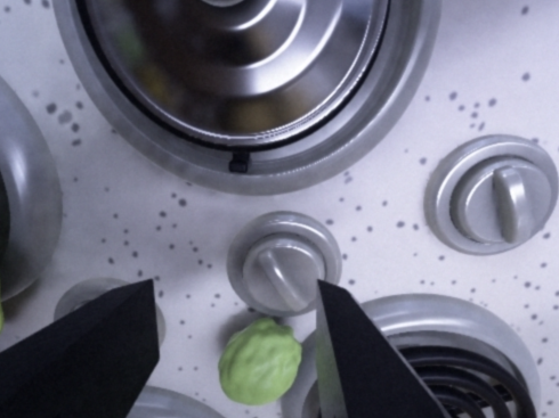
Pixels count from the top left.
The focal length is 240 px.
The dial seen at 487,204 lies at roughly 9.4 cm from the camera.
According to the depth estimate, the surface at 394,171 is 10.3 cm from the camera.
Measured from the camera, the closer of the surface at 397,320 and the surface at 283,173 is the surface at 283,173.
